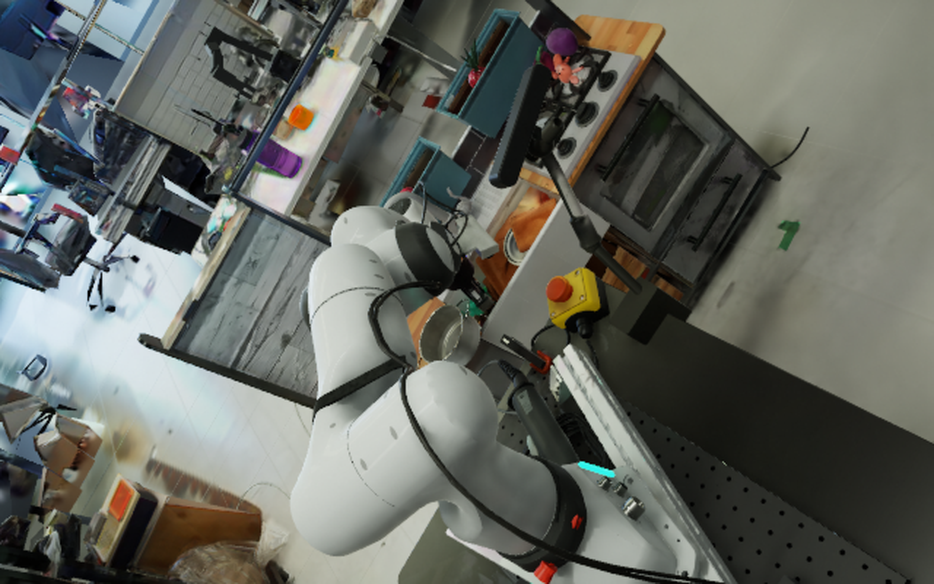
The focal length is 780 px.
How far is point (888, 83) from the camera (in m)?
1.804
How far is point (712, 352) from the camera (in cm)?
103.7
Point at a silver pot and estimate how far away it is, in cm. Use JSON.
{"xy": [450, 327], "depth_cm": 167.0}
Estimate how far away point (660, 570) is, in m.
0.856
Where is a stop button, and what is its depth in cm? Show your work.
Position in the image: (575, 298)
Opposite edges: (571, 271), (584, 338)
Size in the image = √((584 - 571)² + (338 - 271)²) = 68 px
Real size ≈ 10.6 cm
Depth = focal length · real size / size in the image = 780 · 10.6 / 68 = 121.6 cm
